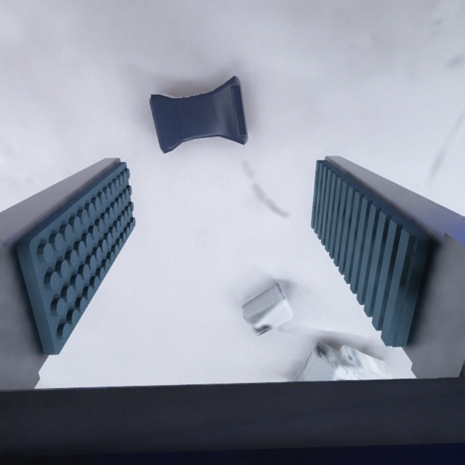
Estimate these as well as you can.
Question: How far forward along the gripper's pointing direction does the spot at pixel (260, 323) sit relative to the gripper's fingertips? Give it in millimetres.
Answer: Roughly 24 mm ahead of the tips.

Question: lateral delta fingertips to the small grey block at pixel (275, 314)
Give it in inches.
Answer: I'd say 0.9 in right.

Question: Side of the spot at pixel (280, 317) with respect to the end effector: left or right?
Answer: Hmm, right.

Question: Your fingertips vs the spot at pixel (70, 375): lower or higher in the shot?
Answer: The fingertips are higher in the shot.

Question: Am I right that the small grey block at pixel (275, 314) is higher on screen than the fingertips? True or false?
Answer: False.

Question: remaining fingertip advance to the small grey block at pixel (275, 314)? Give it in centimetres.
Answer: The small grey block at pixel (275, 314) is 2.4 cm ahead.

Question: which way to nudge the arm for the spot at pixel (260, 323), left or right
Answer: From what I can see, right.

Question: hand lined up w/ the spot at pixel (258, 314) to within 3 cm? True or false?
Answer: false

